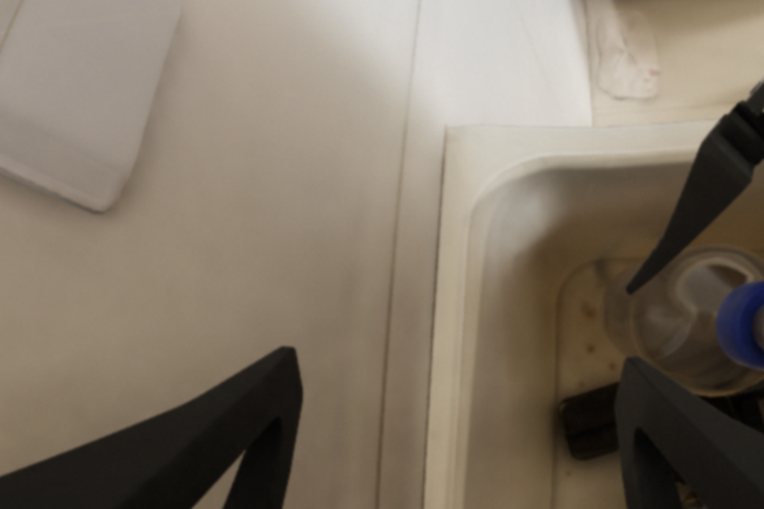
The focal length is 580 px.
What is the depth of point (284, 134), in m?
0.202
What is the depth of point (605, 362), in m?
0.547
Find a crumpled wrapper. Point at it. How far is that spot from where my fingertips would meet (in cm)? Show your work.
Where the fingertips would meet: pixel (459, 379), depth ≈ 11.1 cm
Crumpled wrapper: pixel (635, 42), depth ≈ 131.9 cm
Forward = object depth − fingertip depth = 131.9 − 11.1 = 120.8 cm
Right of the fingertips ≈ 41.8 cm
Down from the fingertips ≈ -35.7 cm
Straight-line distance = √(forward² + right² + down²) = √(120.8² + 41.8² + (-35.7)²) = 132.7 cm
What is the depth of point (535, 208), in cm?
41.1
